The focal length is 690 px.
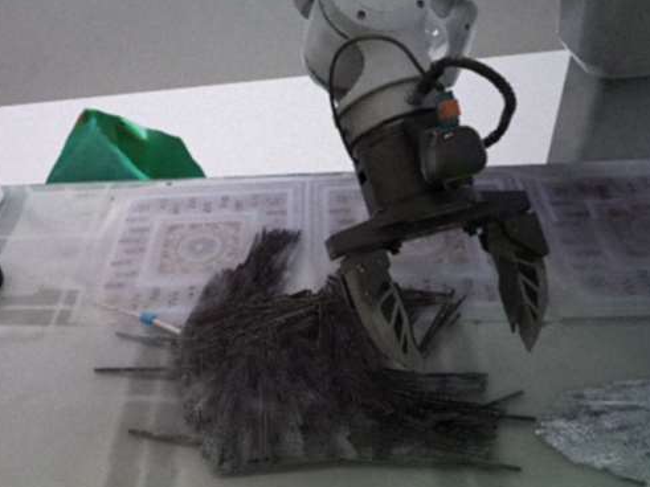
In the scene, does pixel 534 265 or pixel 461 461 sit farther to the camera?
pixel 461 461

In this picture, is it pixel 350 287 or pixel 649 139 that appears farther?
pixel 649 139

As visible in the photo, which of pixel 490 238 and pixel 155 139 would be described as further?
pixel 155 139

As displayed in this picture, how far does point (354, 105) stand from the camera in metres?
0.498

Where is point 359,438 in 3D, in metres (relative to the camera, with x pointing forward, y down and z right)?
(0.562, 0.160, 0.027)

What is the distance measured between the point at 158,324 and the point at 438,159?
1.198ft

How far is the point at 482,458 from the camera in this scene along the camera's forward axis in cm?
56.1

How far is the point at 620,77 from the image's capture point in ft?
2.815

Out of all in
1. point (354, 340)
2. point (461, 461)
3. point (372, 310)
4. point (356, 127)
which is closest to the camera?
point (372, 310)

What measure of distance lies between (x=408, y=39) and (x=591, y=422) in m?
0.341

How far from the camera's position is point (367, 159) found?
0.495 m

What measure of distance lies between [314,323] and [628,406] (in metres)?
0.266

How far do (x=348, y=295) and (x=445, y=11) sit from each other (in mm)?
424

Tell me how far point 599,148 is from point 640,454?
0.466 metres

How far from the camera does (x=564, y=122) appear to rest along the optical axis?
96.9cm

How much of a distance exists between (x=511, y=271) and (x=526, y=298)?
0.067 feet

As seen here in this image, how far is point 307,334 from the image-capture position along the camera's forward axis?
0.623 metres

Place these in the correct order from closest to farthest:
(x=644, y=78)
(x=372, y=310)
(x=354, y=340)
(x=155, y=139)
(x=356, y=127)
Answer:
(x=372, y=310)
(x=356, y=127)
(x=354, y=340)
(x=644, y=78)
(x=155, y=139)

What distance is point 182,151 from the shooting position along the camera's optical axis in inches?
48.22

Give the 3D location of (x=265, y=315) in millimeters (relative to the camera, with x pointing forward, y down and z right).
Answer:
(643, 68, -57)

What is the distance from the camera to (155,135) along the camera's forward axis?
119.9 centimetres

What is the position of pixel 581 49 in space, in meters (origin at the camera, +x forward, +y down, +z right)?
(0.850, -0.219, 0.287)

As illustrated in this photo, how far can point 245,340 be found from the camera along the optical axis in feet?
2.053
